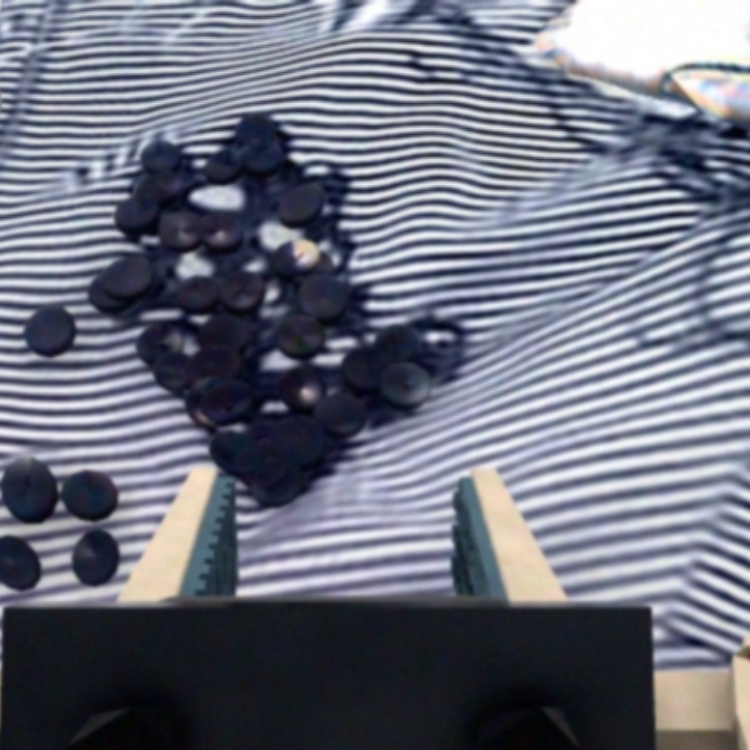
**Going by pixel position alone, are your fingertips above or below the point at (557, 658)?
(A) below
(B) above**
B

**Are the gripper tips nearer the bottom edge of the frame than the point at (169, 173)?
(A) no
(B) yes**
B

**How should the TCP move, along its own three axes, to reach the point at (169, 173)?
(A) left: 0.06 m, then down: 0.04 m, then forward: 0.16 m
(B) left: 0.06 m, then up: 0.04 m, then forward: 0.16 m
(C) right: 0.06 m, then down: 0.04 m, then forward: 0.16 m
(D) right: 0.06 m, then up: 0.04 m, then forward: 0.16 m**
B

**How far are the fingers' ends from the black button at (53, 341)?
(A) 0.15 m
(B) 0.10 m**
A

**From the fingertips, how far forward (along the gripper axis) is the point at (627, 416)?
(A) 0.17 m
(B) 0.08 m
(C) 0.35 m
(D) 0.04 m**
B

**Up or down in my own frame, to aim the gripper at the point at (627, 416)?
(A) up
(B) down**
B

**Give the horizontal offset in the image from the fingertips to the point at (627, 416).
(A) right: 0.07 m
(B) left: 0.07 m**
A

